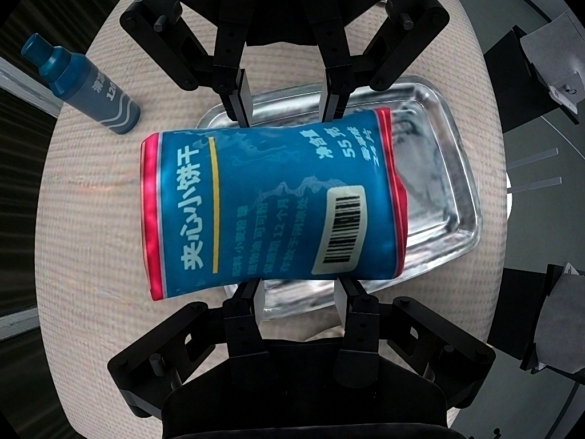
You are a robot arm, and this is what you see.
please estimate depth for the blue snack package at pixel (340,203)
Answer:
About 12.0 cm.
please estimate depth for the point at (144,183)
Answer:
About 15.0 cm.
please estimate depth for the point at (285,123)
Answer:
About 20.6 cm.
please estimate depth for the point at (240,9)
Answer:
About 5.9 cm.
